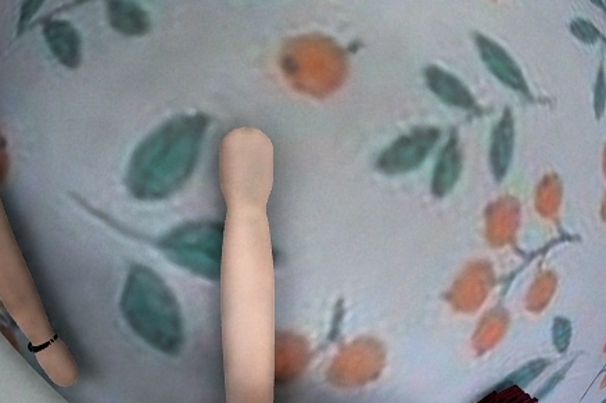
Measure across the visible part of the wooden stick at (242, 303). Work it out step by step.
Actual span ≈ 1.5 cm
Edge pixels: (220, 303), (274, 303)
Span in pixels = 274 - 220 = 54 px
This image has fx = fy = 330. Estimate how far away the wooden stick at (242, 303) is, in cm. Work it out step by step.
Depth = focal length × actual span / span in pixels = 330 × 1.5 / 54 = 9.2 cm
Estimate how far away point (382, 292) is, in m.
0.104
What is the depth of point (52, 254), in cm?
10.2
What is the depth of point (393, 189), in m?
0.098
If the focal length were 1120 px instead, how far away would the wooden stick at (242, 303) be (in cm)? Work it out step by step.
Depth = focal length × actual span / span in pixels = 1120 × 1.5 / 54 = 31.1 cm
